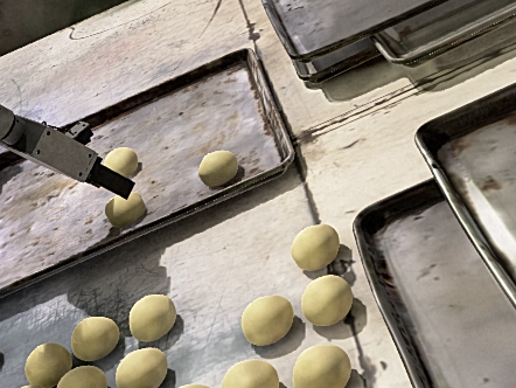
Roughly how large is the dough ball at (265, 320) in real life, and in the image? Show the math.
Actual size ≈ 6.0 cm
Edges: (242, 332), (292, 307)
Size in pixels = √((292 − 242)² + (332 − 307)²) = 56 px
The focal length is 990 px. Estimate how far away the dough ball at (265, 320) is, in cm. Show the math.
Distance = focal length × actual size / size in pixels = 990 × 6.0 / 56 = 106.1 cm
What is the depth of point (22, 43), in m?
2.325
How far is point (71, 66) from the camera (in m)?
2.059
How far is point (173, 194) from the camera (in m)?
1.428
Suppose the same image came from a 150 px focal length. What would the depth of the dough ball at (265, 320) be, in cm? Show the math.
Distance = focal length × actual size / size in pixels = 150 × 6.0 / 56 = 16.1 cm
